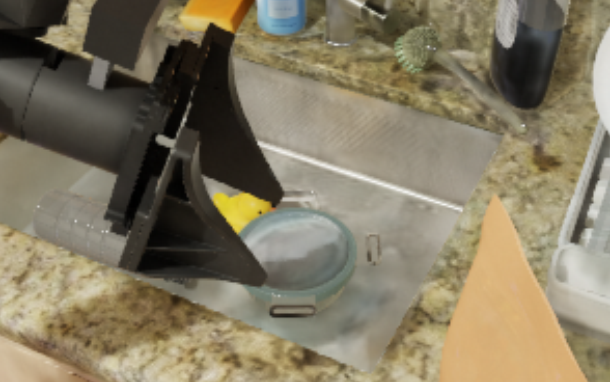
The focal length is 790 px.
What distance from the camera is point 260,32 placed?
3.535 feet

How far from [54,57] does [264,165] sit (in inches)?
5.65

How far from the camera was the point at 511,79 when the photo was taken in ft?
3.009

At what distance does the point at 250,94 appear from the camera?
3.599ft

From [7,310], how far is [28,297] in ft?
0.067

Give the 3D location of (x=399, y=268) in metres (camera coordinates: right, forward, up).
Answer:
(0.117, 0.966, -0.096)

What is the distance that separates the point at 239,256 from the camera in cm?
47.2

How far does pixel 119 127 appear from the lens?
1.462ft

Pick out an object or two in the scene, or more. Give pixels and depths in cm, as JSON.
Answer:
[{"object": "green dish brush", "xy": [420, 48], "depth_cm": 96.4}, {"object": "round translucent container", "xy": [308, 270], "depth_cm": 89.5}, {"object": "orange sheet", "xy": [505, 306], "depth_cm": 52.2}]

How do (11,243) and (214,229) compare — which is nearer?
(214,229)

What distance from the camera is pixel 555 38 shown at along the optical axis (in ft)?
2.830

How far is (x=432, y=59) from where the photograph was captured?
3.180 ft

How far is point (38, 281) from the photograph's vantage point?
754 millimetres

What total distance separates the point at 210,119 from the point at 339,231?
0.449m

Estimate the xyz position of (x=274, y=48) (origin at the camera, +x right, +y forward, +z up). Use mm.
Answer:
(-38, 1047, 184)

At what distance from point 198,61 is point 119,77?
0.045 m
